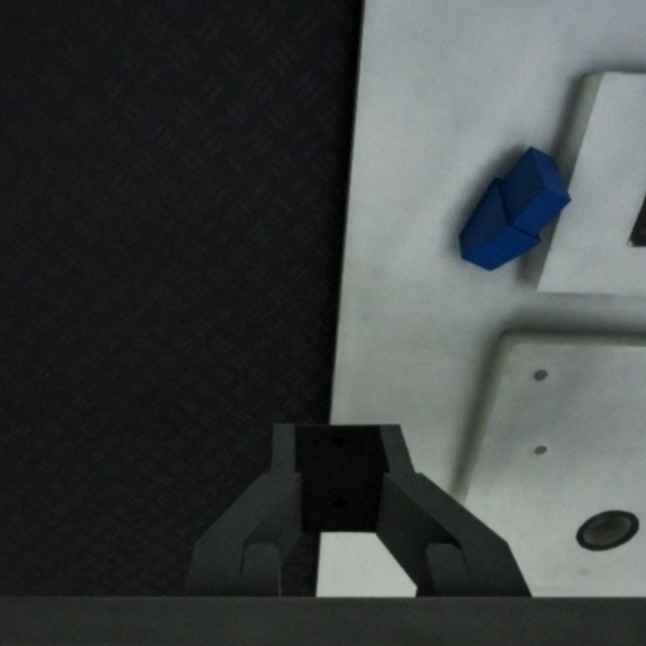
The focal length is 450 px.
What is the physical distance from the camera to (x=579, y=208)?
11.3cm

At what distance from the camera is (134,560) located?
18.8 cm

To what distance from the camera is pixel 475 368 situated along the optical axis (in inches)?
5.64

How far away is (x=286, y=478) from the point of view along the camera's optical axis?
85 mm

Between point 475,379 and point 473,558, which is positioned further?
point 475,379

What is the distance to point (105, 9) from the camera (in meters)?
0.103

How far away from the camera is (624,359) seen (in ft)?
0.438

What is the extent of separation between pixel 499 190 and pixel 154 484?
15.4 centimetres

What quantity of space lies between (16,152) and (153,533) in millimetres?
148

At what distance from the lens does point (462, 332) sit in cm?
13.7

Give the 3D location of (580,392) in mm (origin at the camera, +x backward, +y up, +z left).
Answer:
(-138, -21, -77)

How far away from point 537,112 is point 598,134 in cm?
1.4

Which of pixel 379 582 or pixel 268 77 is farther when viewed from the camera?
pixel 379 582

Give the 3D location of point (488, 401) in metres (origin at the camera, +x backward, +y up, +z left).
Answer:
(-0.143, -0.025, -0.051)

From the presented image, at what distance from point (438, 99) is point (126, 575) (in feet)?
0.715

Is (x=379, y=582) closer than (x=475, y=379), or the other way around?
(x=475, y=379)

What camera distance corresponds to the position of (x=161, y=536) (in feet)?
0.598
